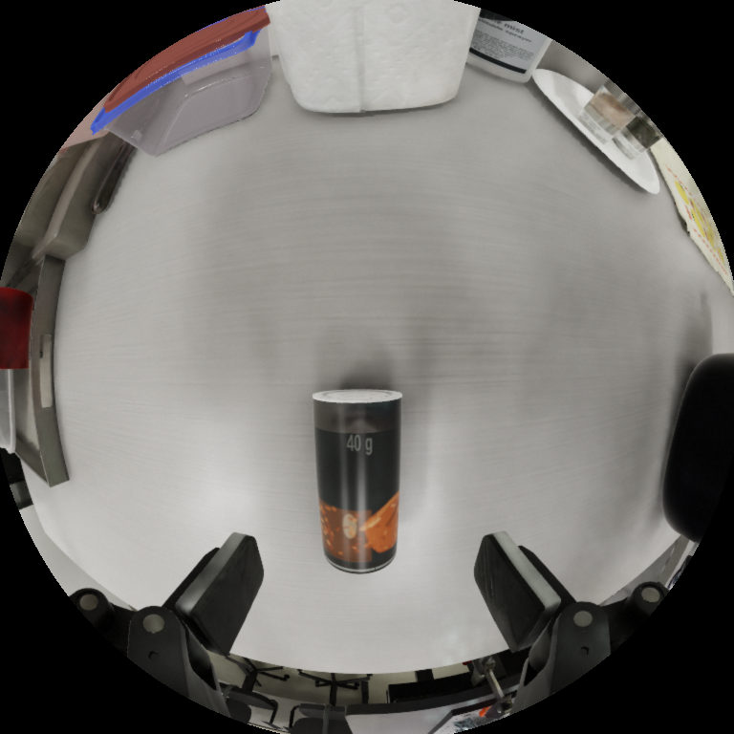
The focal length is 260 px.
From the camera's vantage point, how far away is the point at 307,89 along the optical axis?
0.345 ft

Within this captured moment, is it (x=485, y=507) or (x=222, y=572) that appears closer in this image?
(x=222, y=572)

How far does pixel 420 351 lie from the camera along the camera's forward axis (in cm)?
13.8

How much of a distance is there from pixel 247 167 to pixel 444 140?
148mm

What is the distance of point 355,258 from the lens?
0.137 m

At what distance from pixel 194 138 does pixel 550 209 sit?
0.316m

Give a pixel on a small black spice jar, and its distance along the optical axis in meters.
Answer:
(366, 465), 0.098 meters

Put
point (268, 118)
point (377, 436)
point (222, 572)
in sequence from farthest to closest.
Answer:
point (268, 118) > point (377, 436) > point (222, 572)

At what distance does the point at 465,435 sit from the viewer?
0.138m

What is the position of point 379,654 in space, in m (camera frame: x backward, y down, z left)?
(-0.140, 0.280, -0.013)

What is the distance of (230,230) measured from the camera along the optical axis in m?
0.137

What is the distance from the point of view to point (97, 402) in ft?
0.450

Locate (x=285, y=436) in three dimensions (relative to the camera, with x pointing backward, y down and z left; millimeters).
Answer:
(-138, 39, 46)

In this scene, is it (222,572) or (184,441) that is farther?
(184,441)

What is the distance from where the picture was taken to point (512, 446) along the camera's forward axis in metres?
0.138

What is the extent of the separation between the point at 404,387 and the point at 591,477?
176mm

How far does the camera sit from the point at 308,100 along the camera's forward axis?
0.118 meters

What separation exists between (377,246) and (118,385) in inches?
8.59
